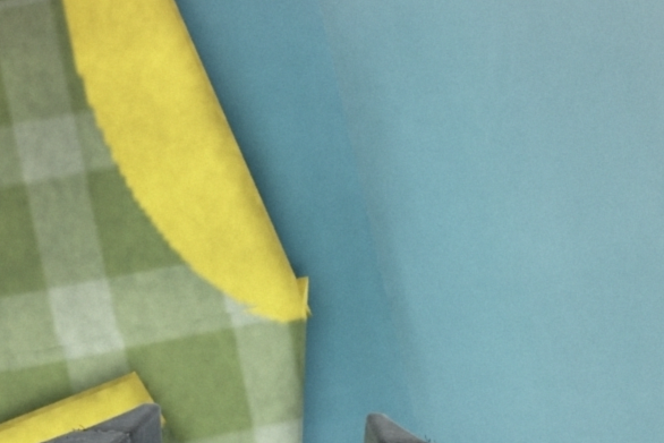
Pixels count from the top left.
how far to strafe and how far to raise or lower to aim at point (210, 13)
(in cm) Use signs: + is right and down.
[-1.4, -6.2]
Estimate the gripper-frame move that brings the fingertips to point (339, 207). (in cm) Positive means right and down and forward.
[+1.6, -1.9, +6.1]
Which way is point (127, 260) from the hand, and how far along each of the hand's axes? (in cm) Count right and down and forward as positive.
[-3.5, -1.0, +4.9]
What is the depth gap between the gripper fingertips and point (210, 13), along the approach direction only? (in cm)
7.9
